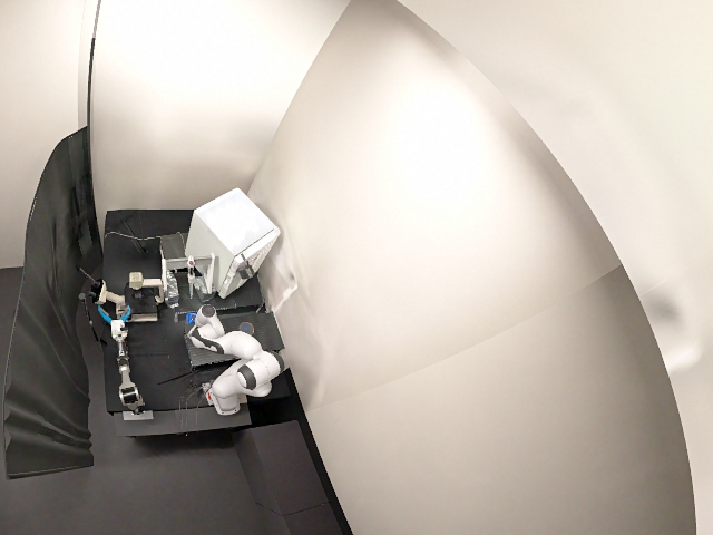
Does the white mini fridge @ column 230, row 240 sit beyond the 79 cm mark from the camera? Write 1 for yes and 0 for no. -> 1
Does the point at column 220, row 298 sit beyond the 100 cm mark from the camera? Write 1 for yes and 0 for no. -> 1
Does the beige microscope @ column 147, row 300 sit beyond the 93 cm mark from the camera? Write 1 for yes and 0 for no. -> 1
Does the point at column 427, row 516 sit beyond the 200 cm mark from the camera? Write 1 for yes and 0 for no. -> 0
Does the point at column 540, row 426 sit beyond the 30 cm mark from the camera? Write 1 for yes and 0 for no. -> 1
Does the point at column 257, row 417 sit beyond the 100 cm mark from the camera? Write 1 for yes and 0 for no. -> 1
